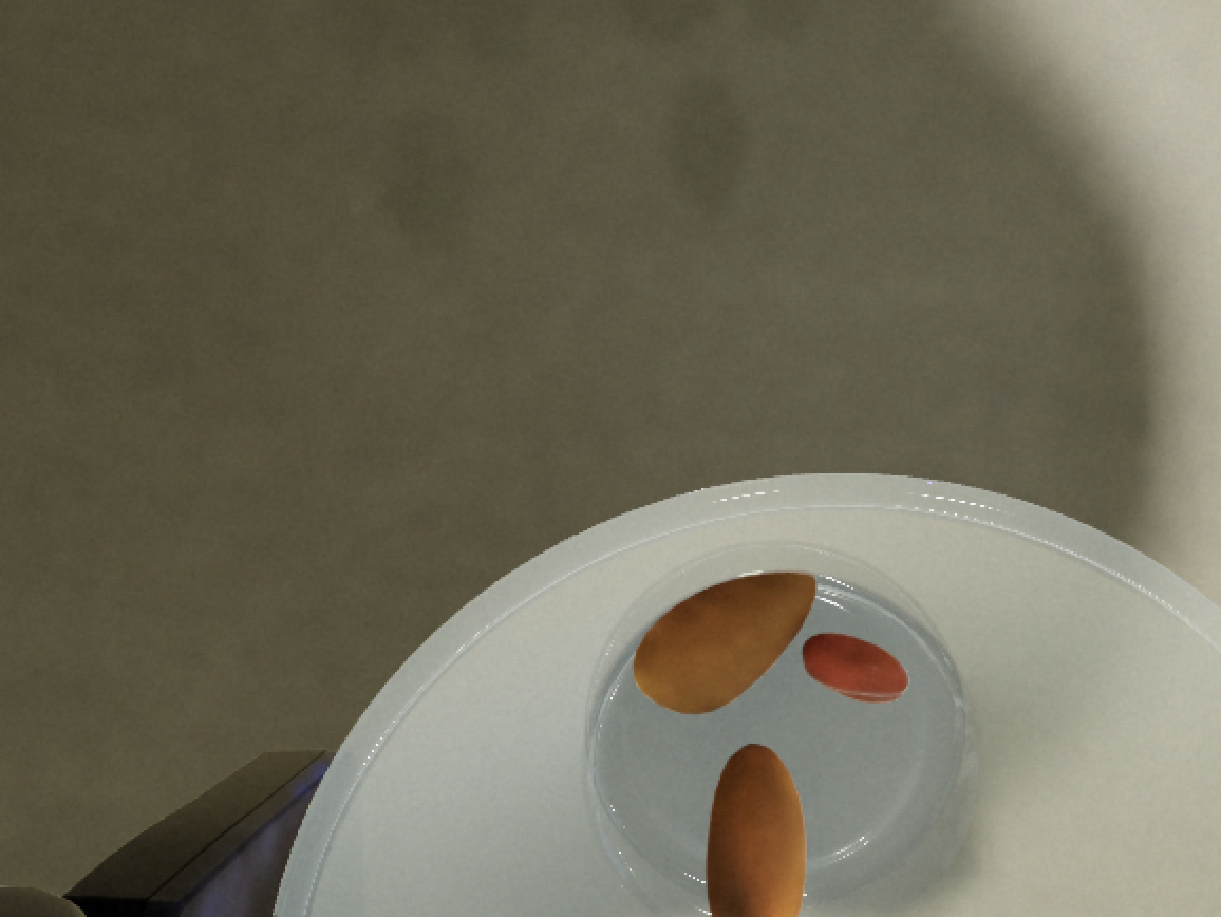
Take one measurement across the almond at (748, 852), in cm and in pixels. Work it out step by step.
Real size ≈ 1.2 cm
Opposite edges: (705, 852), (806, 852)
Size in the image = 806 - 705 = 101 px
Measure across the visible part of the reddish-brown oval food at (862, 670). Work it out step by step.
Real size ≈ 1.3 cm
Opposite edges: (803, 644), (905, 690)
Size in the image = sqrt((905 - 803)^2 + (690 - 644)^2) = 112 px
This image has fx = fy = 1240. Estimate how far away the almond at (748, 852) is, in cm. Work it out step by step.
Depth = focal length * real size / size in the image = 1240 * 1.2 / 101 = 14.7 cm
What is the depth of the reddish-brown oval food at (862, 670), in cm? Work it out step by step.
Depth = focal length * real size / size in the image = 1240 * 1.3 / 112 = 14.4 cm
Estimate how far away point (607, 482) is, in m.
0.203
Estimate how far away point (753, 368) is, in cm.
20.2
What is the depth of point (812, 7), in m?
0.197
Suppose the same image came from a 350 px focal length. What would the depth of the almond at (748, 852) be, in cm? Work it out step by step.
Depth = focal length * real size / size in the image = 350 * 1.2 / 101 = 4.2 cm
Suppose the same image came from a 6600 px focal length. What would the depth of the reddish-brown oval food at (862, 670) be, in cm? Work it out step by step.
Depth = focal length * real size / size in the image = 6600 * 1.3 / 112 = 76.6 cm
